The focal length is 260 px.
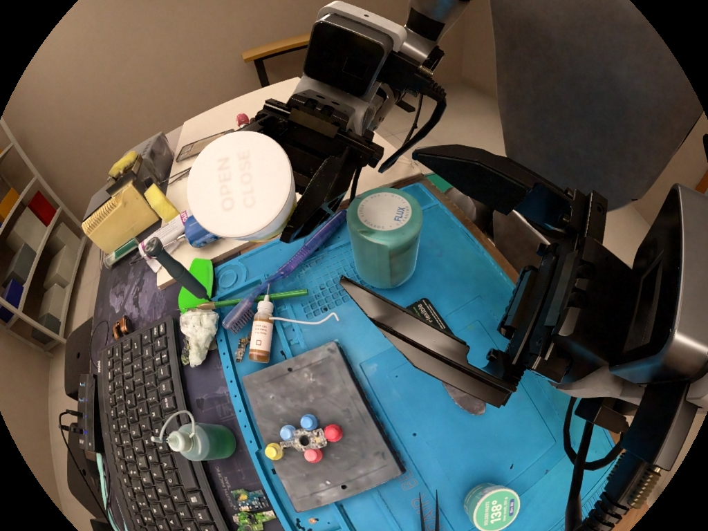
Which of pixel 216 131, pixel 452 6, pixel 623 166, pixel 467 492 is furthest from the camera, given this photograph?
pixel 216 131

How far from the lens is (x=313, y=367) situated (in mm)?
207

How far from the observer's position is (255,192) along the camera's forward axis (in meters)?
0.07

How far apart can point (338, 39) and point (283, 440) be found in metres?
0.27

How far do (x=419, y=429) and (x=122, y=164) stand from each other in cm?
53.0

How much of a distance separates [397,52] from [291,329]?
23.6 centimetres

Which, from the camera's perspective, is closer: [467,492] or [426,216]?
[467,492]

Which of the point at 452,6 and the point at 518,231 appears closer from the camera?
the point at 452,6

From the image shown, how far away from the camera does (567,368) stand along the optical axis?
0.222ft

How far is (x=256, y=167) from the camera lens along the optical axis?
0.233 ft

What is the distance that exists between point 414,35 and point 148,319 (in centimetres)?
49.0

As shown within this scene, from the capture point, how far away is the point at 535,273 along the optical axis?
10.5 cm

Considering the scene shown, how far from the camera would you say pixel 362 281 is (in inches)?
10.38

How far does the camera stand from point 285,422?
18.3 cm

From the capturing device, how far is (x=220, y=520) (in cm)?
12.9

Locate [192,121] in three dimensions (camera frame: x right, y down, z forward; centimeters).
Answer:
(-49.4, -44.1, 61.7)

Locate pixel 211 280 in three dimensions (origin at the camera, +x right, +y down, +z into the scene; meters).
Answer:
(-0.164, 0.017, 0.274)
